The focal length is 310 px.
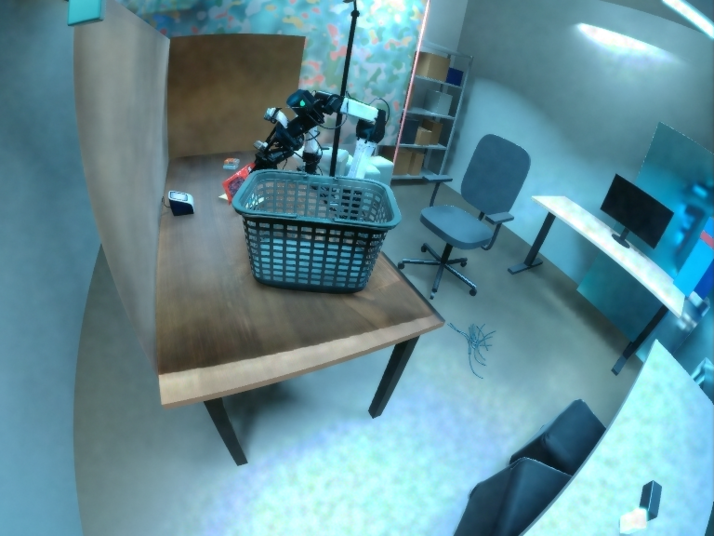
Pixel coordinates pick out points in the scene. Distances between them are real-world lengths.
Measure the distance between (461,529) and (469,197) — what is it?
2087 millimetres

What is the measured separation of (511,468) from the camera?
2.953ft

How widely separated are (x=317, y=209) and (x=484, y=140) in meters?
1.64

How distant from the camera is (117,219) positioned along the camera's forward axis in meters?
0.47

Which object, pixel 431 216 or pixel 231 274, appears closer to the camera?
pixel 231 274

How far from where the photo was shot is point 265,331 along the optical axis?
79.1 cm

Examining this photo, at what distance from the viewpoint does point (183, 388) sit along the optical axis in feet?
1.99

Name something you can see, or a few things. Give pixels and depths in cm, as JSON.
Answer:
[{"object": "grey plastic basket", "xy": [297, 264], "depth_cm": 84.8}, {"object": "barcode scanner", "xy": [182, 201], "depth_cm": 112.0}]

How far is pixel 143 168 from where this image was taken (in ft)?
2.55

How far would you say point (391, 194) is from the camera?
0.92m

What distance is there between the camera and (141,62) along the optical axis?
23.78 inches

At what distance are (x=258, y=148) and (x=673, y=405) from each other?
1.94m

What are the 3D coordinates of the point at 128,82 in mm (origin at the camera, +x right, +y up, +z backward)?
(-524, 426, -498)

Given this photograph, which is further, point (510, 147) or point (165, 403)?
point (510, 147)

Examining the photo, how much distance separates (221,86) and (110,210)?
1531mm

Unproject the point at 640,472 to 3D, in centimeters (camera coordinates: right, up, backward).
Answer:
(84.5, -60.9, -51.8)

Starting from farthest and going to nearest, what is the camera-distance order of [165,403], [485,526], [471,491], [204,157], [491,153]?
[491,153] > [204,157] > [471,491] > [485,526] > [165,403]

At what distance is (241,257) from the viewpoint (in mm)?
1017
